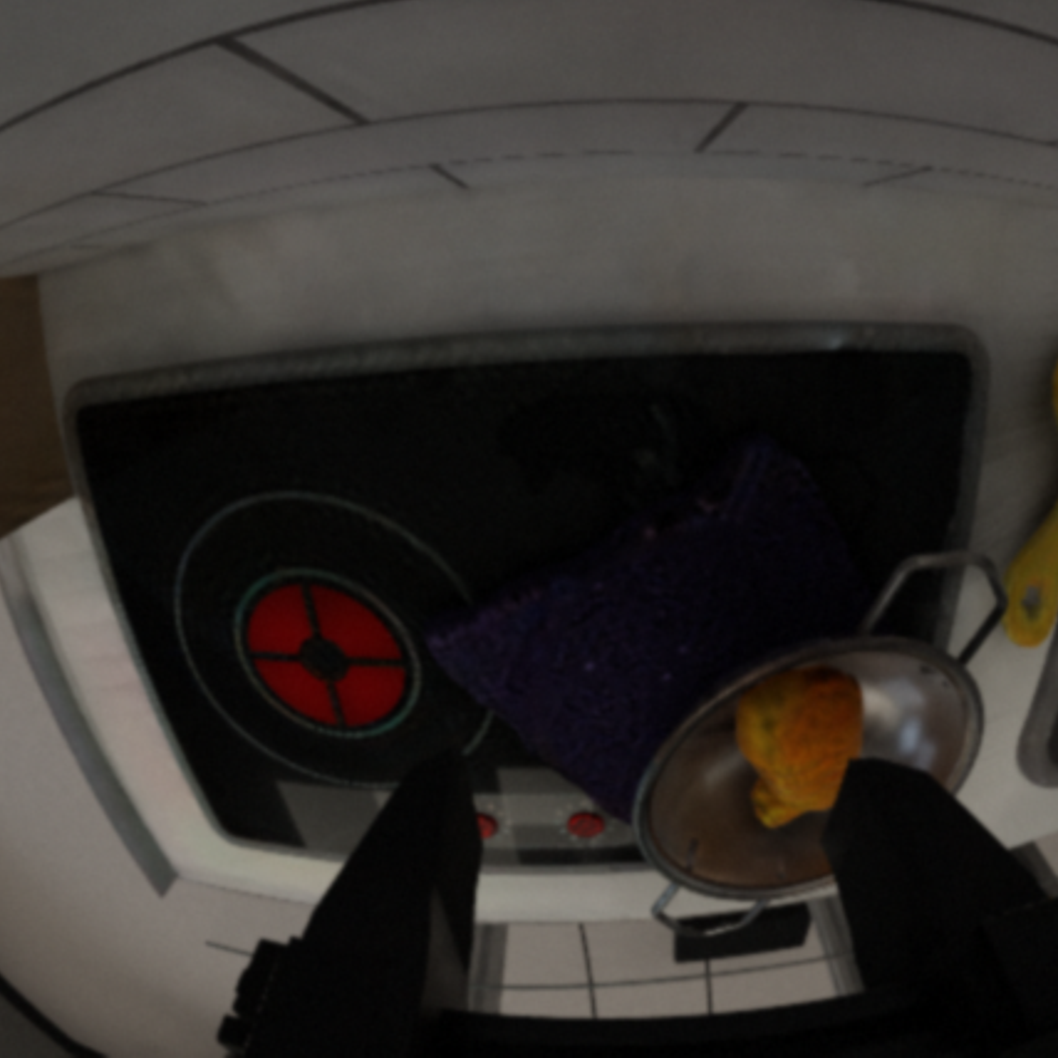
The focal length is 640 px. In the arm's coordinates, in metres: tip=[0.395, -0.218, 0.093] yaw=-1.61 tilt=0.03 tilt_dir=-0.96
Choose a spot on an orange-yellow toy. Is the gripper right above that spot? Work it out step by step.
Orange-yellow toy: at (776, 717)
Going straight down, the gripper lands at: (634, 577)
Gap right in the picture: about 0.030 m
Gap up in the picture: about -0.019 m
Picture right, in the arm's axes = (cos(yaw), sin(yaw)) = (cos(-1.61), sin(-1.61)) = (-0.039, -0.999)
Picture up, in the arm's axes = (-sin(yaw), cos(yaw)) = (0.999, -0.039)
Move = gap right * picture right + gap up * picture up = 0.030 * (-0.039, -0.999) + (-0.019) * (0.999, -0.039) = (-0.020, -0.029) m
Goal = tip + move = (0.395, -0.218) + (-0.020, -0.029) = (0.375, -0.247) m
Length of the move = sqrt((-0.020)^2 + (-0.029)^2) = 0.035 m
Lined up (within 0.02 m)? 0.035 >= 0.02, so no
